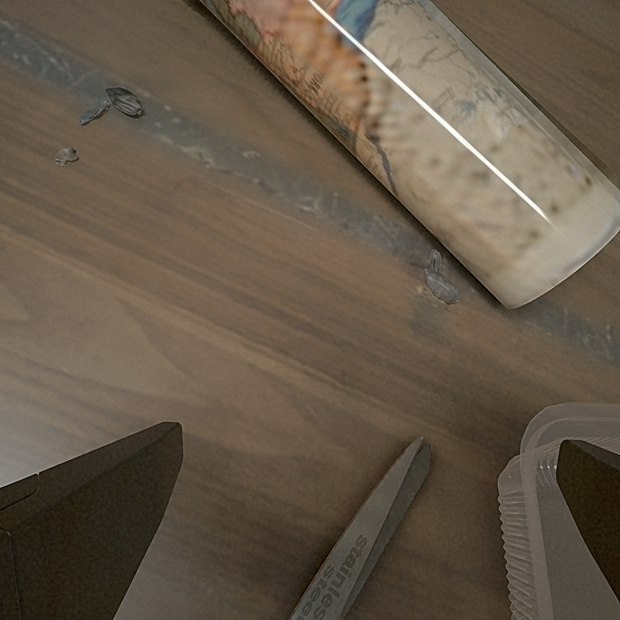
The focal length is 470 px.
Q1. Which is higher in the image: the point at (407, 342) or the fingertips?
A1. The point at (407, 342).

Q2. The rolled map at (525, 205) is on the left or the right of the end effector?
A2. right

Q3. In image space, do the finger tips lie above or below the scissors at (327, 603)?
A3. Above.

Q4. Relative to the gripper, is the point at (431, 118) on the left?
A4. No.

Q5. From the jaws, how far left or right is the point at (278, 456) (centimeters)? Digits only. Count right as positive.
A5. -2.8

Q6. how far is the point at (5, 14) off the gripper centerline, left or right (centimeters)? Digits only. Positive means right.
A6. -15.5

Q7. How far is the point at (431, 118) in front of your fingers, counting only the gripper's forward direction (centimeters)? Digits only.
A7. 8.9

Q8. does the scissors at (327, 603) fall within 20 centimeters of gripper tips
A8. Yes.

